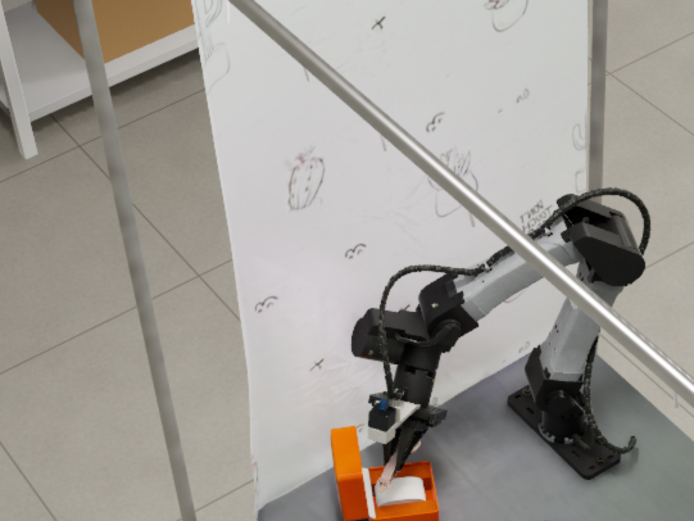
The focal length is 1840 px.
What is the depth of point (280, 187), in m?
2.383
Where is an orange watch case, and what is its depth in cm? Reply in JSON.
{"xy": [352, 484], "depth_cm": 260.2}
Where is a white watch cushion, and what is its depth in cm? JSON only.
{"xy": [414, 489], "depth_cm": 269.1}
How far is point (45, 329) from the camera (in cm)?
414.3
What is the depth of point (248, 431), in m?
3.860
